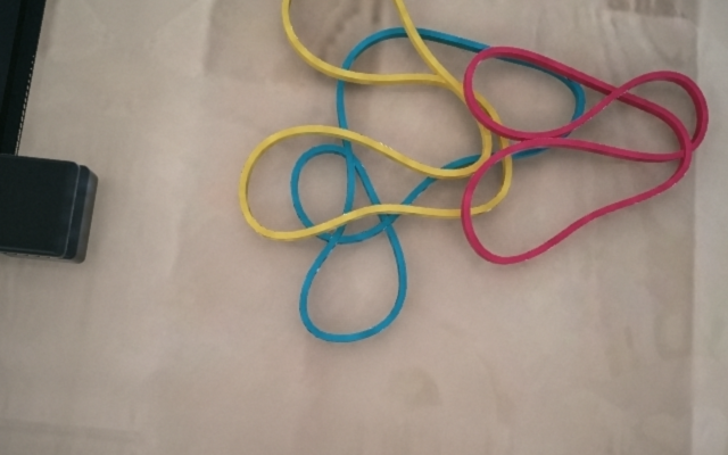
**Question:** distance camera the blue rubber band seen at (332, 238)
No need to be exact.
**Answer:** 0.22 m

**Question:** At what distance from the camera does the yellow rubber band seen at (278, 237) appear? No need to be exact.
**Answer:** 0.21 m

**Question:** depth of the red rubber band seen at (551, 135)
No need to be exact.
**Answer:** 0.22 m

**Question:** Camera-to-pixel (107, 399) range? No need to be exact.
**Answer:** 0.21 m

**Question:** what depth is pixel (681, 193) at
No need to be exact.
**Answer:** 0.23 m

**Question:** Depth reading at pixel (228, 220)? No need to be exact.
**Answer:** 0.22 m

**Question:** Measure the blue rubber band seen at (332, 238) to the red rubber band seen at (551, 135), straight line. No need to be exact.
**Answer:** 0.07 m

